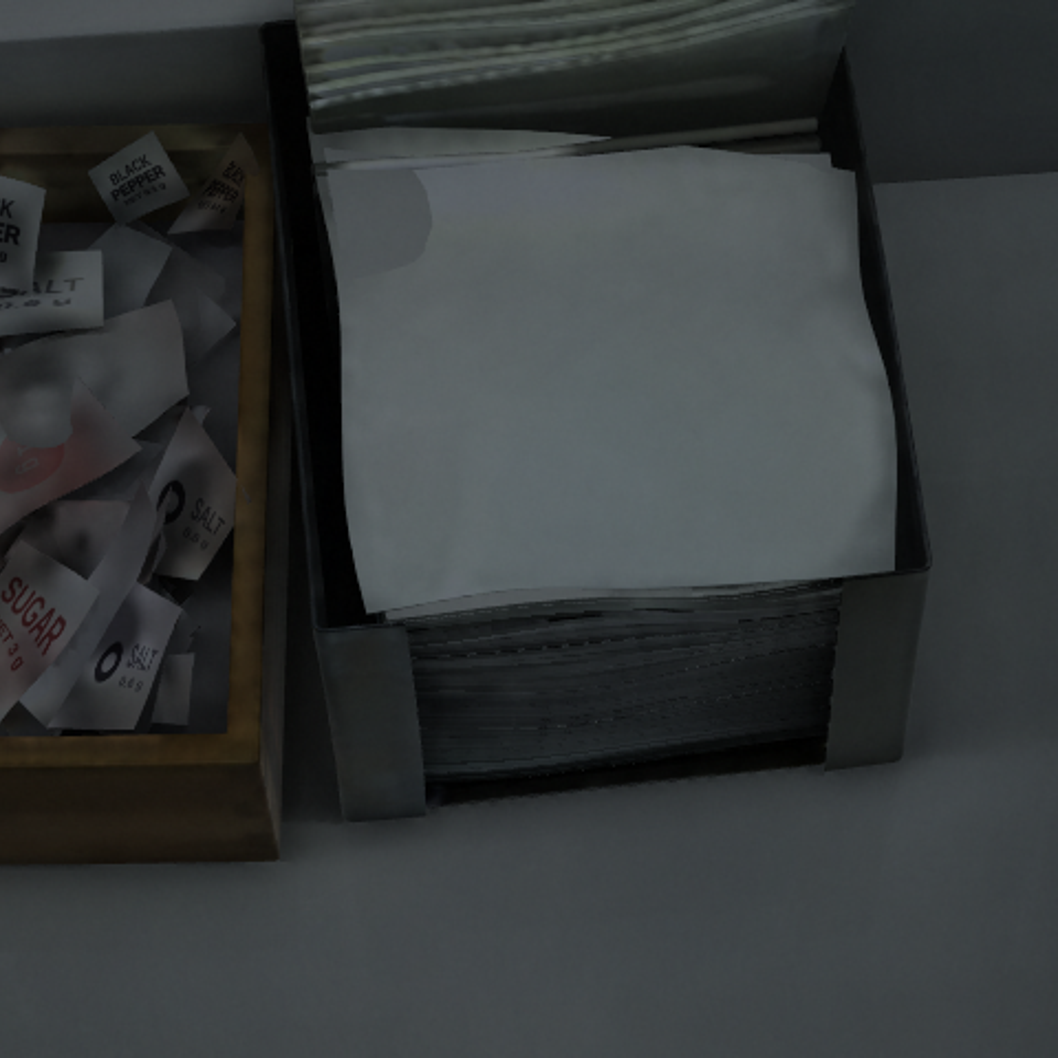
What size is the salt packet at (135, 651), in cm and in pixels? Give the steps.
Actual size ≈ 3.6 cm
Edge pixels: (89, 729), (167, 599)
Size in pixels = √((167 − 89)² + (729 − 599)²) = 152 px
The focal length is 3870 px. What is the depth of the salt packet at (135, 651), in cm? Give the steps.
Depth = focal length × actual size / size in pixels = 3870 × 3.6 / 152 = 91.7 cm
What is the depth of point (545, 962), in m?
0.94
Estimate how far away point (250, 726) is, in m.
0.91
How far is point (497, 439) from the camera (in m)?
0.89
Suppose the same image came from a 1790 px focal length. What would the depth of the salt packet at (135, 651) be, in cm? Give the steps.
Depth = focal length × actual size / size in pixels = 1790 × 3.6 / 152 = 42.4 cm
